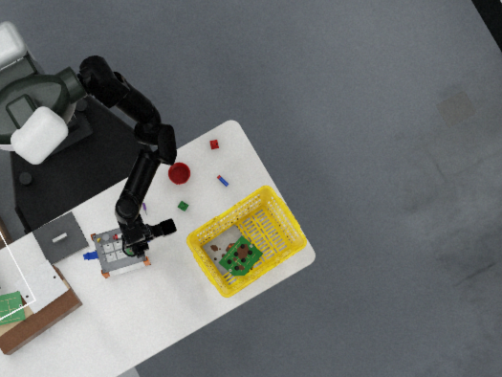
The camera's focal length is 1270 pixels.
[request] how far is the board near <249, 255> from the carton near <33, 322> in real life
A rough figure will do. Reply in plain English.
[reply] The distance is about 0.8 m.
[request] For a 0.34 m opening, is the yellow basket narrow enough?
[reply] yes
[request] What's the straight distance from the yellow basket near <230, 289> over to the keypad near <105, 235>? A rough figure will do. Reply in plain English.
[reply] About 0.5 m apart.
[request] depth from camera for the carton near <33, 322>
A rough figure will do. Reply in plain English.
[reply] I'd estimate 4.4 m.
[request] Quick question, how long is the yellow basket? A rough figure will do. Reply in plain English.
[reply] About 0.4 m, I think.
